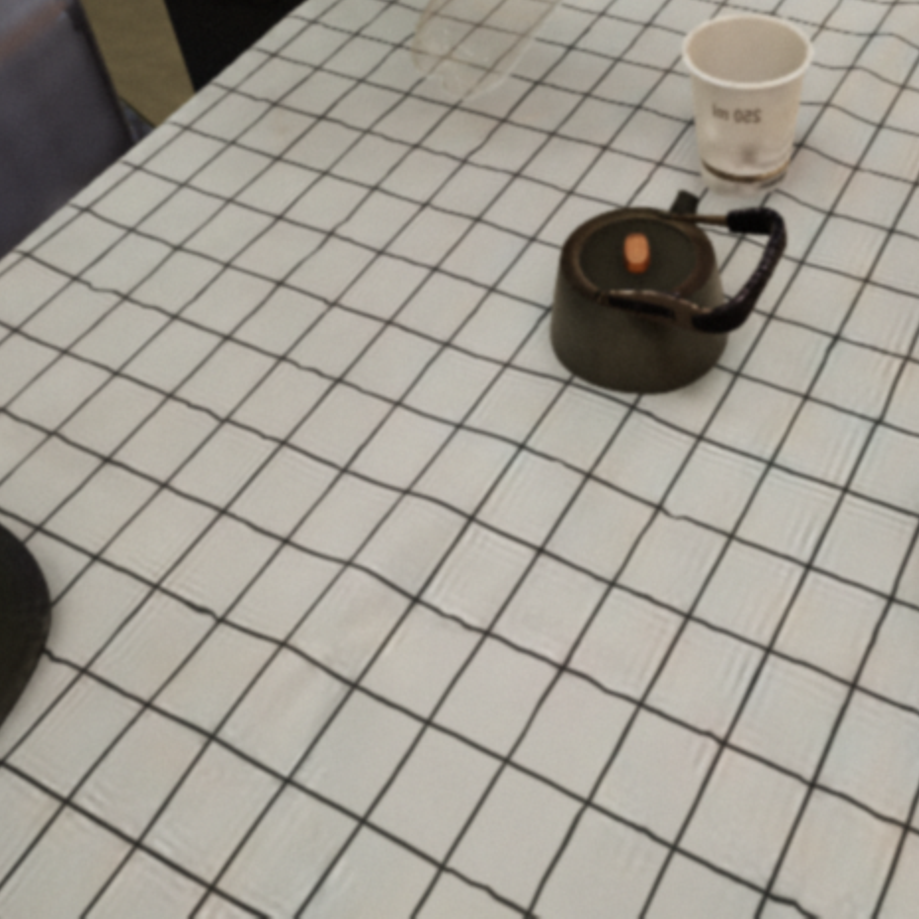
how long the white cup is (millimeters)?
=> 105
How wide must the gripper open to fit around the white cup (millimeters)?
=> 61
Please tell me the depth of the clear plastic bottle located at x=461, y=14 as seen from the camera. Report lengths in millimeters.
=> 695
